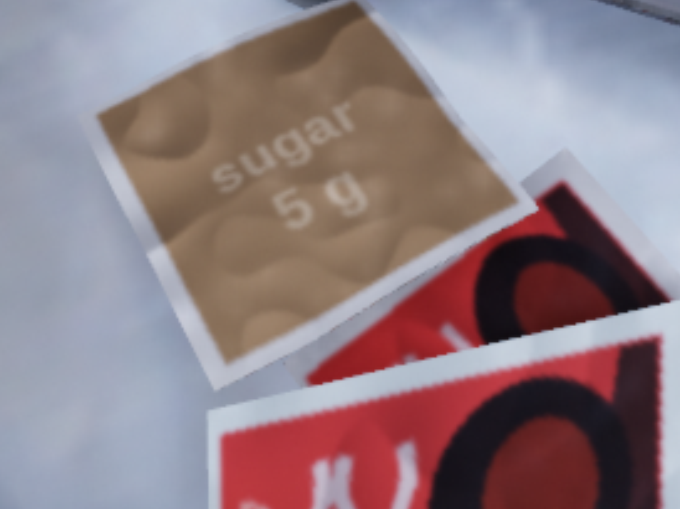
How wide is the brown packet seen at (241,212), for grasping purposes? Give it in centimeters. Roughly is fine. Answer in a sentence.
The true width of the brown packet seen at (241,212) is 4 centimeters.
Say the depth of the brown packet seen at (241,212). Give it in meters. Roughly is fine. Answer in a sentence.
The camera is separated from the brown packet seen at (241,212) by 0.16 meters.
